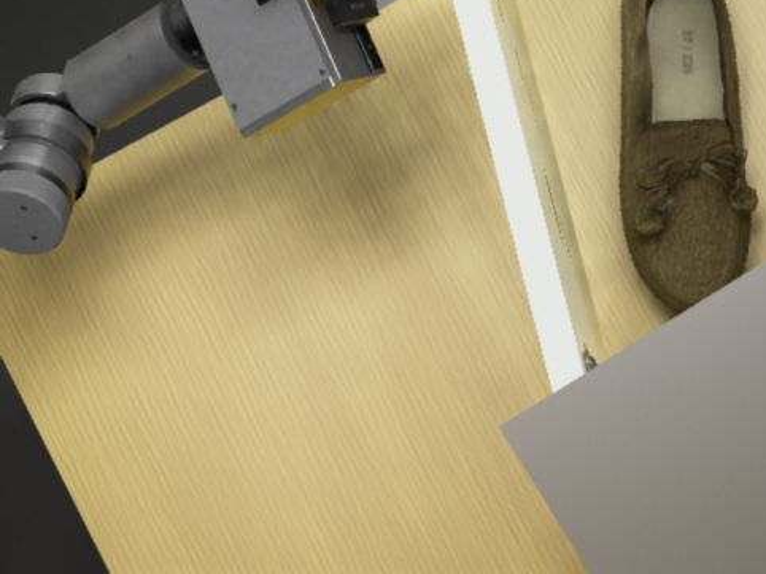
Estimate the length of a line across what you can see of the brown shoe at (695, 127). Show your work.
Physical span ≈ 8.1 cm
Endpoints: (620, 138), (740, 121)
Span in the image = √((740 − 620)² + (138 − 121)²) = 121 px
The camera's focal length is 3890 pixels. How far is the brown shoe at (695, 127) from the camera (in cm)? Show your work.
Depth = focal length × physical span / span in the image = 3890 × 8.1 / 121 = 260.4 cm
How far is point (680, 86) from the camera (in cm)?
261.9
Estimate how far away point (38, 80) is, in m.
2.34
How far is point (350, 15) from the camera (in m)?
2.21
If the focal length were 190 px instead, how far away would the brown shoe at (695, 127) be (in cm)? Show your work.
Depth = focal length × physical span / span in the image = 190 × 8.1 / 121 = 12.7 cm
